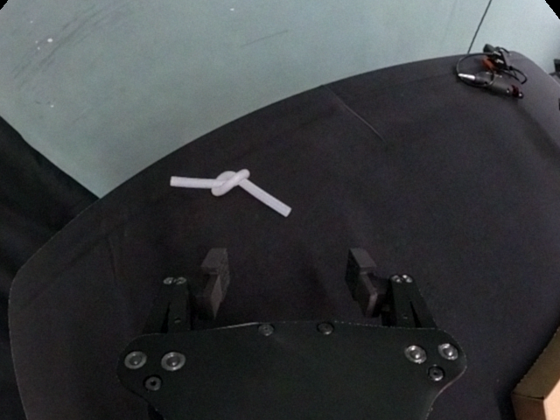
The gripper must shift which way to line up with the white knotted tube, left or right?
Left
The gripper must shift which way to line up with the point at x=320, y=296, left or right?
Right
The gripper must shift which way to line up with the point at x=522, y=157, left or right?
Right
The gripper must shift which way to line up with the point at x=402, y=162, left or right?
Right
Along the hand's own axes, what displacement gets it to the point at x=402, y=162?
Right by 0.104 m, then up by 0.045 m, then forward by 0.095 m
